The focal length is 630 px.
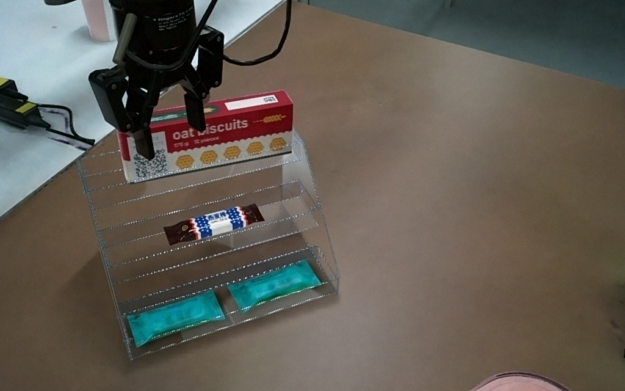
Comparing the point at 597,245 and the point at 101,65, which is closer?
the point at 597,245

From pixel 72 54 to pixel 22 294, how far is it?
70.3 centimetres

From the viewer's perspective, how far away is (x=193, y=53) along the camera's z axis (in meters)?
0.613

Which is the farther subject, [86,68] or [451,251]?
[86,68]

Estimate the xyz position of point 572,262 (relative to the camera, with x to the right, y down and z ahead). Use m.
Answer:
(0.413, 0.106, 1.003)

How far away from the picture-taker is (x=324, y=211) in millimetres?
1066

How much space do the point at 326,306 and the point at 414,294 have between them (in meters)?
0.135

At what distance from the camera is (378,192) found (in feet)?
3.640

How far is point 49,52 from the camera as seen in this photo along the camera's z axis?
1.423m

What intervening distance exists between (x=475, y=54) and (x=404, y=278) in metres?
0.750

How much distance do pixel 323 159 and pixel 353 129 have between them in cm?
11.7

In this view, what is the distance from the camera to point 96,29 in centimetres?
144.6

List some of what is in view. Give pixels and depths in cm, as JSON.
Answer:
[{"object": "snack bar", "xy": [174, 231], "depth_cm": 89.3}, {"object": "clear acrylic stand", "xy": [284, 205], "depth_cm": 96.1}, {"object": "power brick", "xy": [28, 116], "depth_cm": 119.7}]

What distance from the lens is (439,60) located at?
147.1 centimetres

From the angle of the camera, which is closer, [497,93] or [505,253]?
[505,253]

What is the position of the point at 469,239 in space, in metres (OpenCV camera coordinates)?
(0.257, 0.071, 1.032)

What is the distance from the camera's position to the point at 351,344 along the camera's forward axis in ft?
2.847

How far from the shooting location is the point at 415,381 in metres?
0.829
